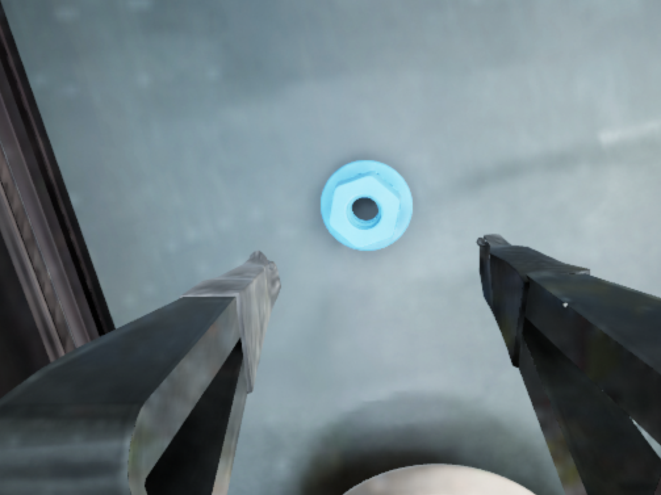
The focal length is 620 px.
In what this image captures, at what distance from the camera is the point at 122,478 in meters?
0.07

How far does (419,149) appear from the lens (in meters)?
0.23

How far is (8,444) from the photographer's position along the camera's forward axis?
7.4cm

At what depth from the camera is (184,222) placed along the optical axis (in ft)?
0.81

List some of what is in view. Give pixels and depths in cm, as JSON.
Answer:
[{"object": "blue toy", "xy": [342, 188], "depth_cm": 22.0}]

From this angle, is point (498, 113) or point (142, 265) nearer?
point (498, 113)

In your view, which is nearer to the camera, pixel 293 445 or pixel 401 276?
pixel 401 276

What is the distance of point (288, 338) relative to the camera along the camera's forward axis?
0.25 meters

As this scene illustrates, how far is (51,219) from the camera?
9.30 inches

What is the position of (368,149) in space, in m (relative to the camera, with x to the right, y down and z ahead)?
(0.014, -0.037, 0.229)

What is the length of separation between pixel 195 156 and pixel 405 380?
122mm

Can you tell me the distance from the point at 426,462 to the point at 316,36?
0.582 ft

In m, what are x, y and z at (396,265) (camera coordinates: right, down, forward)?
(0.026, 0.007, 0.240)

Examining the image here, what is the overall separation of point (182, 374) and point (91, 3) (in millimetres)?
186

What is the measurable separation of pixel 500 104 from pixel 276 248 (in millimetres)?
100

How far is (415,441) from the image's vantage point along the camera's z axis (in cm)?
25.9

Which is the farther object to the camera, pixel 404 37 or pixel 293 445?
pixel 293 445

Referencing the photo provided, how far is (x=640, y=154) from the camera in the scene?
21.6cm
